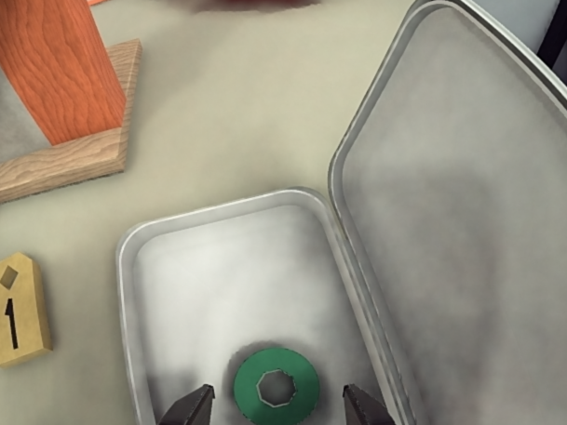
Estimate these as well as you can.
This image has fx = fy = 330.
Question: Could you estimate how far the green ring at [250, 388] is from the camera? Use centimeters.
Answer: 10.5 cm

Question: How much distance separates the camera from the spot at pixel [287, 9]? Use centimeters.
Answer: 27.0 cm

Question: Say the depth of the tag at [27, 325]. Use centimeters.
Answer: 11.9 cm

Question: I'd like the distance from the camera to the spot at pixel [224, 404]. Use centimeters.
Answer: 10.9 cm

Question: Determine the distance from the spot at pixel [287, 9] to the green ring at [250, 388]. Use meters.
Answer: 0.299 m

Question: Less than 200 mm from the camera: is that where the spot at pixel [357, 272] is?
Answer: yes

